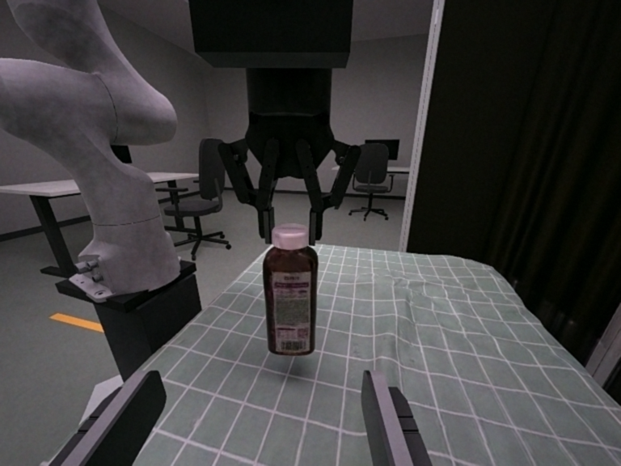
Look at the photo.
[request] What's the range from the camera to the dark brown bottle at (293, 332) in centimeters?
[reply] 26.4cm
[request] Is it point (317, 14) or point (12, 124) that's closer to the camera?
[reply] point (317, 14)
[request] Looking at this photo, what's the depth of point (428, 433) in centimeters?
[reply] 24.0cm
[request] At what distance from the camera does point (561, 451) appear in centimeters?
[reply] 22.6cm
